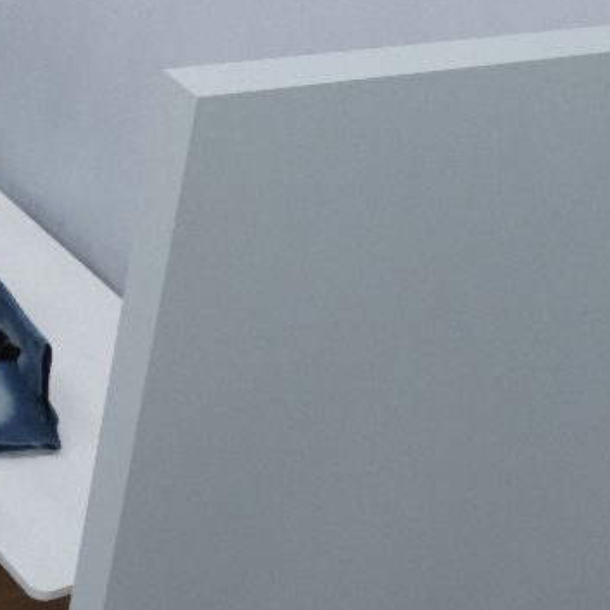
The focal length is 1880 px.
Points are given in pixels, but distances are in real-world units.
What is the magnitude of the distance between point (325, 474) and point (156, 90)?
1477mm

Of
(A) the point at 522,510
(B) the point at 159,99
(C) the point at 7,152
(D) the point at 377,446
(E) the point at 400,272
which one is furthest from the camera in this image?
(C) the point at 7,152

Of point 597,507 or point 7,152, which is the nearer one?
point 597,507

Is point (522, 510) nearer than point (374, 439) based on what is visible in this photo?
No

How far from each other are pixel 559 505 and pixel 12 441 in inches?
40.45

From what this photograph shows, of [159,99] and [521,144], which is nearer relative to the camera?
[159,99]

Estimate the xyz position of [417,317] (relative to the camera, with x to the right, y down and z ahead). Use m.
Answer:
(0.123, 0.013, 2.061)

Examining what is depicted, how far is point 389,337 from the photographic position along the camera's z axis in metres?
2.051

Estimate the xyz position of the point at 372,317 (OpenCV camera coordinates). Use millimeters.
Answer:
(72, 13, 2016)

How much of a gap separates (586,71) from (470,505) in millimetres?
585

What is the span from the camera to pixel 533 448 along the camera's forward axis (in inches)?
91.76

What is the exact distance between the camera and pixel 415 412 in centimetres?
214.8

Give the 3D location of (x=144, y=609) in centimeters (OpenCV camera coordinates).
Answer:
(-17.4, 32.9, 204.0)

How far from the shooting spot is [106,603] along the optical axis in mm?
1997

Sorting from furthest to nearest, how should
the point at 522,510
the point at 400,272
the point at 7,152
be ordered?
the point at 7,152 → the point at 522,510 → the point at 400,272

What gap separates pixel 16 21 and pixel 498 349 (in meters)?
1.835

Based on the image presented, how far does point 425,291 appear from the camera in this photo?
2047 millimetres

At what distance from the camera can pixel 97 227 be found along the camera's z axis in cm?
365.7

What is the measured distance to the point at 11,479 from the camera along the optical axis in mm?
3004

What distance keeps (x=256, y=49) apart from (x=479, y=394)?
3.853 feet

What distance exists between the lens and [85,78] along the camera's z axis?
3.587m

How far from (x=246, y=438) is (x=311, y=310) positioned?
0.518 ft

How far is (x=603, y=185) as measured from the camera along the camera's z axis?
2.141 meters
